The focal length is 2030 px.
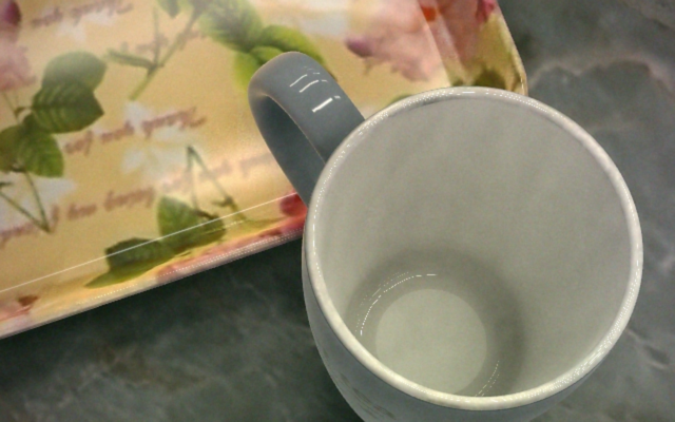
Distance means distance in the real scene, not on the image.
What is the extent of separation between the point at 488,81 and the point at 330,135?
0.276 ft

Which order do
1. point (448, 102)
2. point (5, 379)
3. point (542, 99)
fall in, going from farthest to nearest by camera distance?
point (542, 99) → point (5, 379) → point (448, 102)

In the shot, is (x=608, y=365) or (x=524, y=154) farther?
(x=608, y=365)

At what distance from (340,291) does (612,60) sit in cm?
10.4

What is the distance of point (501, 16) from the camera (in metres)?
0.504

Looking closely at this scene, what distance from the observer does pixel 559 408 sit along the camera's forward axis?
492 mm

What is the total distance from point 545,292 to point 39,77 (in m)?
0.138

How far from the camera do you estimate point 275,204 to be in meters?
0.499

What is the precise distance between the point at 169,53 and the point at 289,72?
79mm

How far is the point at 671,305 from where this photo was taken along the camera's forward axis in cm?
50.3

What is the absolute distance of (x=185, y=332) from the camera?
49.2cm

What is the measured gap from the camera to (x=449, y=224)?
0.478m

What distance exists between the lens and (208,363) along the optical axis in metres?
0.490

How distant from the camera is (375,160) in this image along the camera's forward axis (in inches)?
17.18

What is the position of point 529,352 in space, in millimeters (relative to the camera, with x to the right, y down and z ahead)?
(45, 33, 478)

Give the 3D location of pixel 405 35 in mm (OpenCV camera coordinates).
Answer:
(17, -45, 516)

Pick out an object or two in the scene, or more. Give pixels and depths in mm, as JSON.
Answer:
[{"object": "light grey mug", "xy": [475, 291], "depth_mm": 491}]

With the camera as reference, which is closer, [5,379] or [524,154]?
[524,154]
